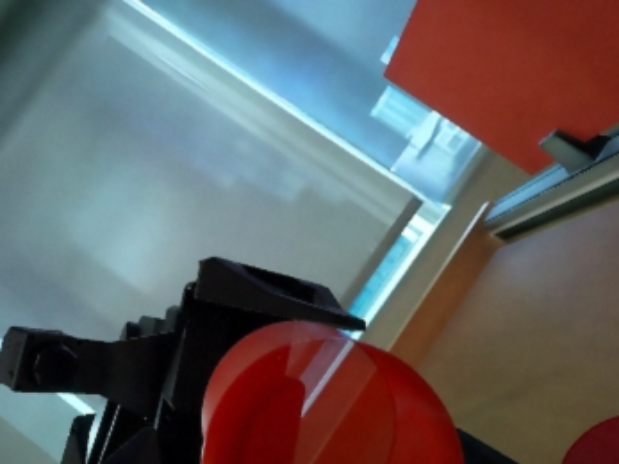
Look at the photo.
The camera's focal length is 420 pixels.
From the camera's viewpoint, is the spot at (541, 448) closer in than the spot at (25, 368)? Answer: no
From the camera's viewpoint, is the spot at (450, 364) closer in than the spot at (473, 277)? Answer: yes
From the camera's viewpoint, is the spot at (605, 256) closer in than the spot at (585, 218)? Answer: yes
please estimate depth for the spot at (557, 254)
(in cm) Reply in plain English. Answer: From where the picture was taken, the spot at (557, 254) is about 69.5 centimetres away.
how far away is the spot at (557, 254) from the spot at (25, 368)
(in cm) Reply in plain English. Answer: The spot at (557, 254) lies at a distance from the spot at (25, 368) of about 72.4 centimetres.
